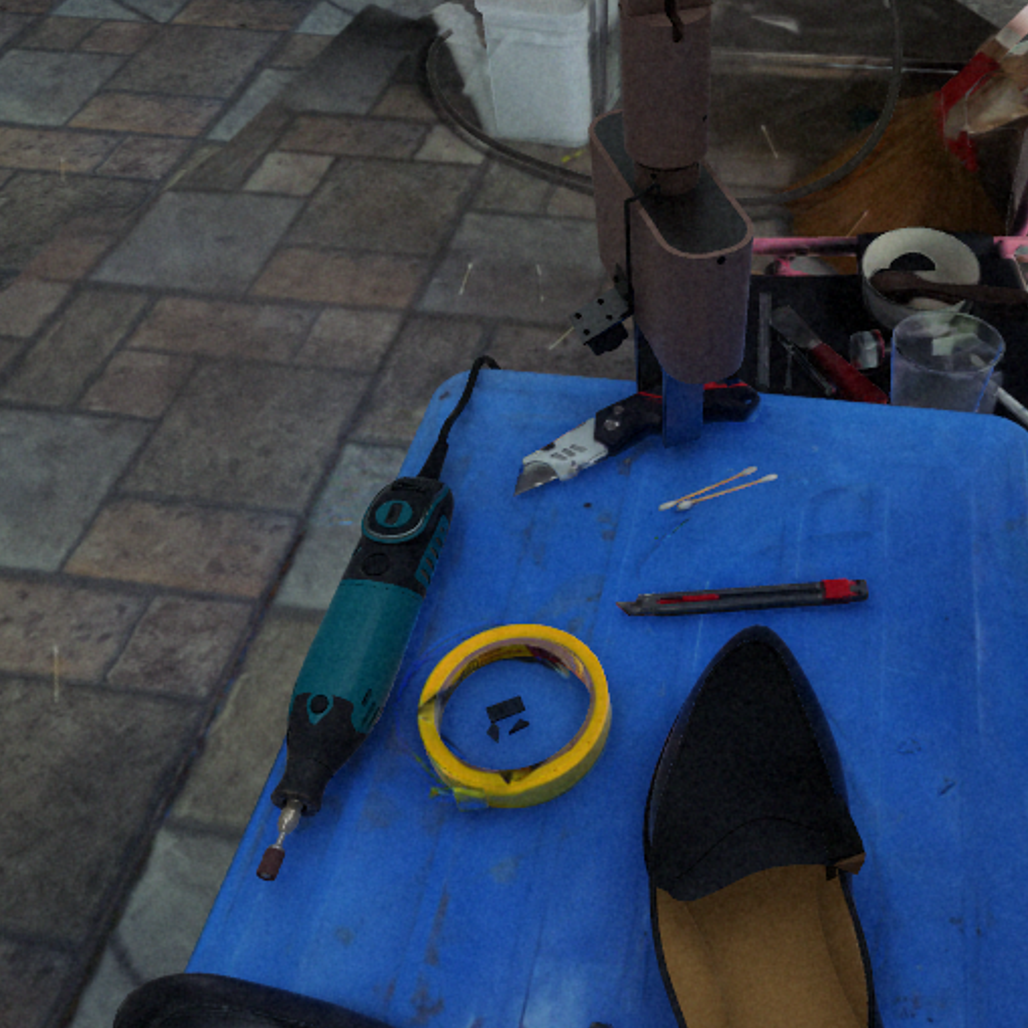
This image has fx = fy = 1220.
The width across the yellow tape roll at (522, 792) works out to 3.9 inches.
